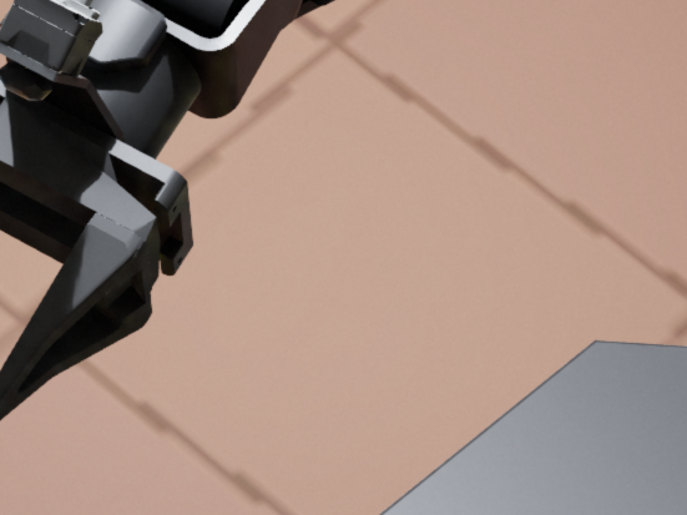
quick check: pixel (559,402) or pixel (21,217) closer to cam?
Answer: pixel (21,217)
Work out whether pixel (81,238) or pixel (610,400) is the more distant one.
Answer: pixel (610,400)
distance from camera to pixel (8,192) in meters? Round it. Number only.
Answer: 1.4
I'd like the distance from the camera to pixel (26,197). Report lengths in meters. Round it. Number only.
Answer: 1.4
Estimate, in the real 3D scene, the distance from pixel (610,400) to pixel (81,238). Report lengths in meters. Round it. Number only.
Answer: 1.1
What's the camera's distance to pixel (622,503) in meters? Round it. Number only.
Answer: 2.4
